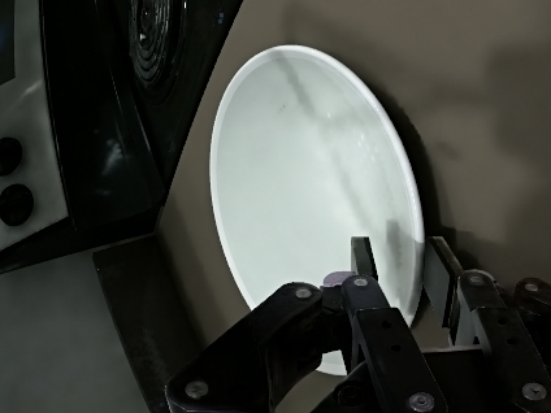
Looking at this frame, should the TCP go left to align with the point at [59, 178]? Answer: Yes.
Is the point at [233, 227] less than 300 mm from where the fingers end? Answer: Yes.
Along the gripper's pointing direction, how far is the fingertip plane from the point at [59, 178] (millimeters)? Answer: Around 266 mm.
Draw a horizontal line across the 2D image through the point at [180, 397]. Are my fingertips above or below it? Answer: Above.
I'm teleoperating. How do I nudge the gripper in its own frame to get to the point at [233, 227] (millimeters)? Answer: 100 mm left; 43 mm down; 136 mm forward.
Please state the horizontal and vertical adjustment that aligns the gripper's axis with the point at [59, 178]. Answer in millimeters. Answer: 354 mm left; 29 mm down.
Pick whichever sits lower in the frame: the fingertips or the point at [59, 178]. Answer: The fingertips.
